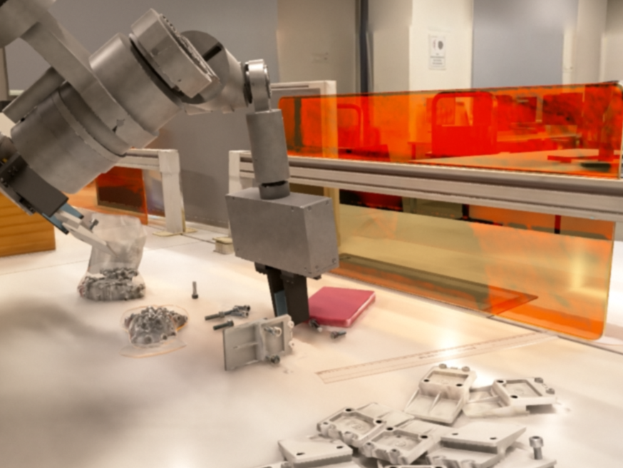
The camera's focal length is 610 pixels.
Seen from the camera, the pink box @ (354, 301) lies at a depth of 85 cm.
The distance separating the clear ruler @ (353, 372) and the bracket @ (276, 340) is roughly 10 cm.
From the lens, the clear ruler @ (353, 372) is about 64 cm away.
